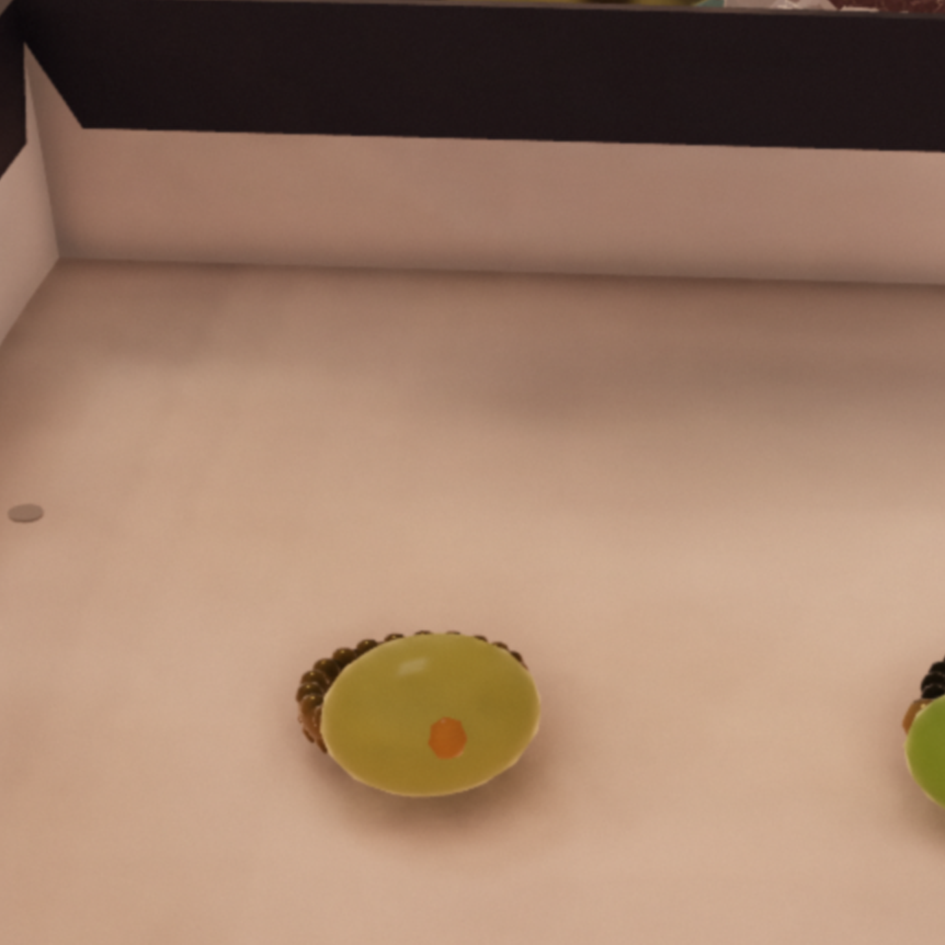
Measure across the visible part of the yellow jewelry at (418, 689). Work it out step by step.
True size ≈ 1.3 cm
Edges: (418, 632), (418, 796)
Size in pixels = 796 − 632 = 164 px
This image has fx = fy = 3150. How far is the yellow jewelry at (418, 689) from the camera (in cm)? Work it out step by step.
Depth = focal length × true size ÷ size in pixels = 3150 × 1.3 ÷ 164 = 25.0 cm
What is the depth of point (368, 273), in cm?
33.2
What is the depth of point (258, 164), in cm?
32.7
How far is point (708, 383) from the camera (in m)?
0.31
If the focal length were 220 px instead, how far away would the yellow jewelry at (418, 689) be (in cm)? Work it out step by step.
Depth = focal length × true size ÷ size in pixels = 220 × 1.3 ÷ 164 = 1.7 cm
